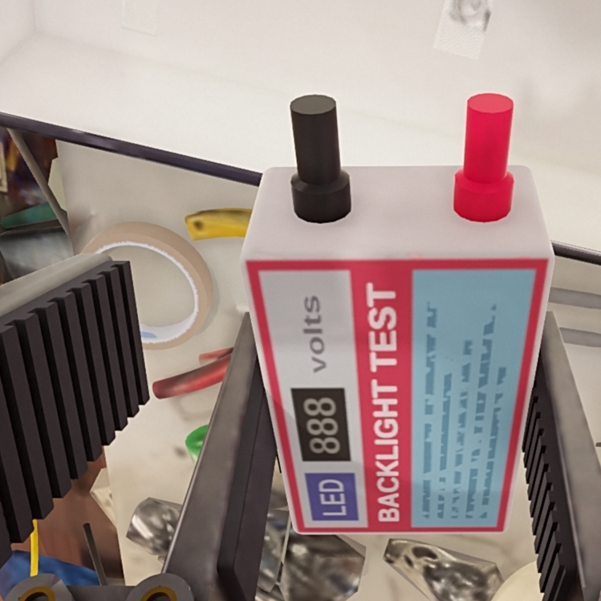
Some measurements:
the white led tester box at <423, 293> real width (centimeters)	5.6
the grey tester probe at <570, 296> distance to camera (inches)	19.0
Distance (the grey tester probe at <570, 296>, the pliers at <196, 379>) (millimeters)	269
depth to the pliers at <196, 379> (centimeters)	51.0
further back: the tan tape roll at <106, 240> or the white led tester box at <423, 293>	tan tape roll
